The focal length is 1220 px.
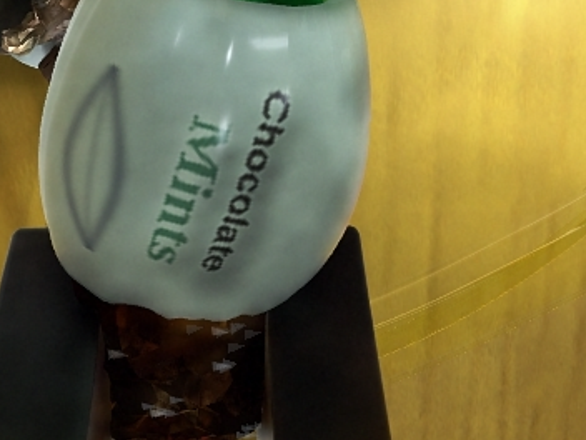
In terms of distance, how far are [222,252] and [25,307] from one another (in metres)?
0.016

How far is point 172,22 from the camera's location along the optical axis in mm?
65

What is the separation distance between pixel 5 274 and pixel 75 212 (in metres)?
0.014

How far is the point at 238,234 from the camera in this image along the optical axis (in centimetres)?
7.1

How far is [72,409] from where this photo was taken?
2.82 inches

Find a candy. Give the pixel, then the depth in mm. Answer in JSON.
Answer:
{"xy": [233, 149], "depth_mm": 68}

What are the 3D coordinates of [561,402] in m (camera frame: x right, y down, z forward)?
(0.054, 0.037, 0.250)

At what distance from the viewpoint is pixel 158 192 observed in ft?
0.225

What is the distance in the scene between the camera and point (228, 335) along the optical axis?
3.11 inches

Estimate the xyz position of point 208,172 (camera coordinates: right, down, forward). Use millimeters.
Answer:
(-5, -3, 68)

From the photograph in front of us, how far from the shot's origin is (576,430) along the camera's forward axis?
25.5 centimetres

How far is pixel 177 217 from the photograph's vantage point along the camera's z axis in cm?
7.0

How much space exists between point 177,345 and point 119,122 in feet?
0.060

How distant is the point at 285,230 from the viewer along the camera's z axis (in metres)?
0.072
